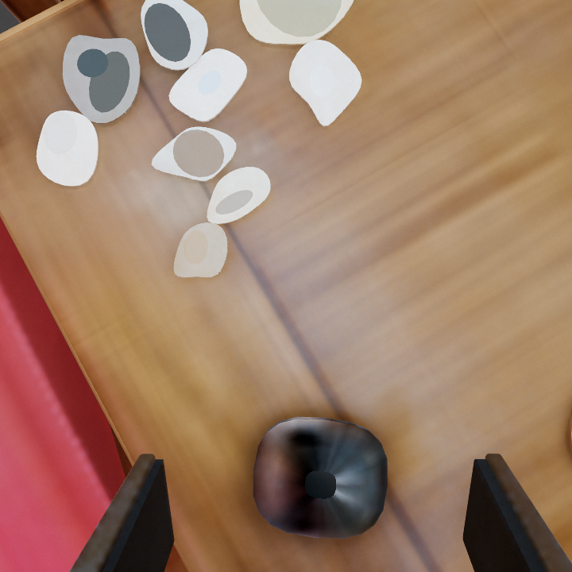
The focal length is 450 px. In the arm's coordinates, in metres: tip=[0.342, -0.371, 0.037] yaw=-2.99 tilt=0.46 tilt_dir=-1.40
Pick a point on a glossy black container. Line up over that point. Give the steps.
Glossy black container: at (318, 465)
Going straight down, the gripper lands at: (318, 460)
Gap right in the image ≈ 0.000 m
Gap up in the image ≈ -0.002 m
Image right, in the arm's axes = (cos(yaw), sin(yaw)) = (cos(-2.99), sin(-2.99)) = (-0.989, -0.151)
Image up, in the arm's axes = (-sin(yaw), cos(yaw)) = (0.151, -0.989)
Move = gap right × image right + gap up × image up = 0.000 × (-0.989, -0.151) + (-0.002) × (0.151, -0.989) = (0.000, 0.002) m
Target = tip + move = (0.342, -0.371) + (0.000, 0.002) = (0.342, -0.369) m
Length of the move = √(0.000² + 0.002²) = 0.002 m
Lined up already (within 0.02 m)? 0.002 < 0.02, so yes
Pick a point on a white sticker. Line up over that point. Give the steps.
White sticker: at (307, 74)
Going straight down, the gripper lands at: (318, 460)
Gap right in the image ≈ -0.005 m
Gap up in the image ≈ 0.159 m
Image right, in the arm's axes = (cos(yaw), sin(yaw)) = (cos(-2.99), sin(-2.99)) = (-0.989, -0.151)
Image up, in the arm's axes = (-sin(yaw), cos(yaw)) = (0.151, -0.989)
Move = gap right × image right + gap up × image up = -0.005 × (-0.989, -0.151) + 0.159 × (0.151, -0.989) = (0.029, -0.156) m
Target = tip + move = (0.342, -0.371) + (0.029, -0.156) = (0.371, -0.527) m
Length of the move = √(0.029² + (-0.156)²) = 0.159 m
Lined up already (within 0.02 m)? 0.159 ≥ 0.02, so no
